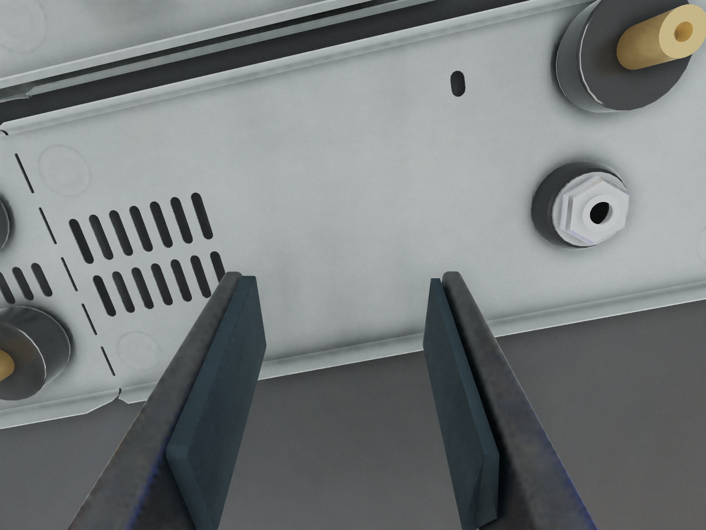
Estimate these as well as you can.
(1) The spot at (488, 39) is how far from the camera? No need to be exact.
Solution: 0.12 metres
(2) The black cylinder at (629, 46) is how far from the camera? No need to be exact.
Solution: 0.10 metres
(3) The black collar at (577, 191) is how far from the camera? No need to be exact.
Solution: 0.12 metres
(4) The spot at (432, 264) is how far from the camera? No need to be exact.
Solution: 0.14 metres
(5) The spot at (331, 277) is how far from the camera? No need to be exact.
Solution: 0.14 metres
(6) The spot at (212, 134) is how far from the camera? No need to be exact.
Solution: 0.13 metres
